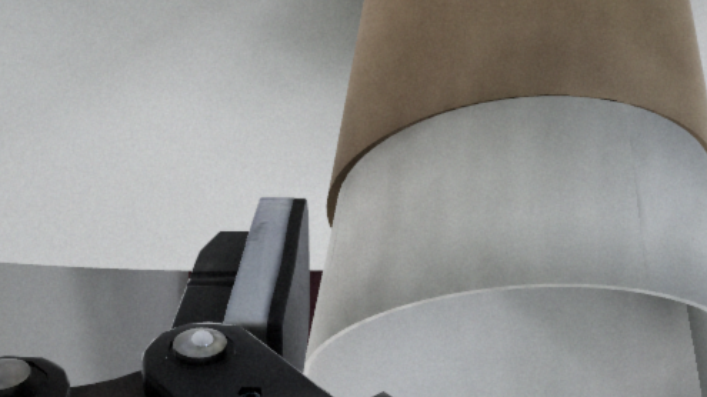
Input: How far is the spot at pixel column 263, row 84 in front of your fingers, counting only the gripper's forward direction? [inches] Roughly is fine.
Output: Approximately 4 in.
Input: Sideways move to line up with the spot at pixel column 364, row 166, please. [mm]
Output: 35 mm to the left.
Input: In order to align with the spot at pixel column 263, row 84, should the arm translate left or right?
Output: Left for the spot at pixel column 263, row 84.
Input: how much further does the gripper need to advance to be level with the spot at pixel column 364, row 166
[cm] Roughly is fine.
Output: It's 1 cm.
